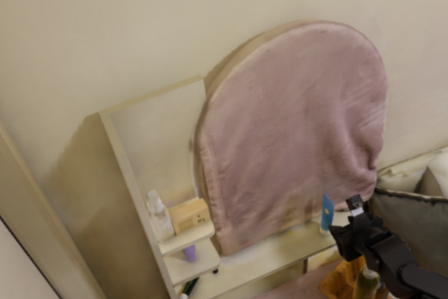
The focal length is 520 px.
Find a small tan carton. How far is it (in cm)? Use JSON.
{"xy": [192, 216], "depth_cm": 100.3}
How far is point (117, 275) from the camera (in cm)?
124.4
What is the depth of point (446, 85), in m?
1.240
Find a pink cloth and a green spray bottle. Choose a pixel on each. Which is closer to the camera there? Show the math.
Pink cloth: pixel (254, 128), depth ≈ 97.2 cm
Green spray bottle: pixel (365, 295), depth ≈ 118.5 cm
Comparison: 97.2 < 118.5
Answer: pink cloth
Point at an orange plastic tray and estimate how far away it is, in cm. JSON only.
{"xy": [340, 280], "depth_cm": 126.6}
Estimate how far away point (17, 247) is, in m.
0.851
